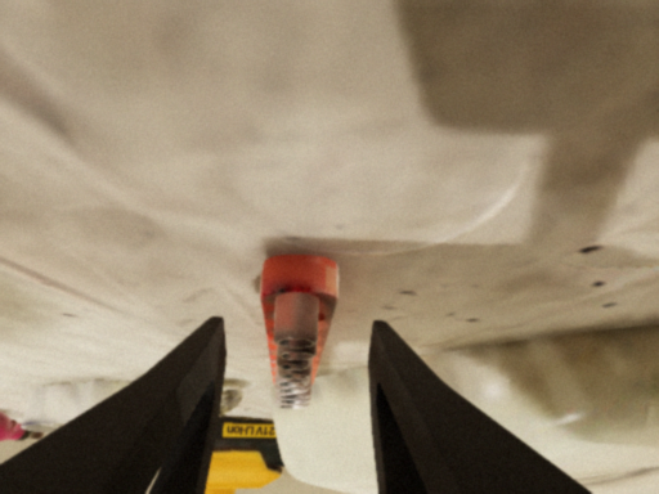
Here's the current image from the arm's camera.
Q1. As seen by the hand camera, should the hand move up or down to line up on pixel x=247, y=472?
A1. Down

Q2. What planar nudge makes the fingers point straight at pixel x=288, y=445?
A2. 0.5 in left / 5.6 in down

Q3. In the image from the wrist camera, what shift lines the gripper up on pixel x=583, y=381?
A3. 3.8 in right / 1.7 in down

Q4. Where does pixel x=247, y=472 sit, left or right, with respect to the gripper?
A4. Left

Q5. Quick check: fingertips to pixel x=288, y=445, along the approach axis, how far?
A5. 2.8 in

Q6. Along the approach direction, how far must the gripper still advance to reach pixel x=583, y=381?
A6. 1.0 in

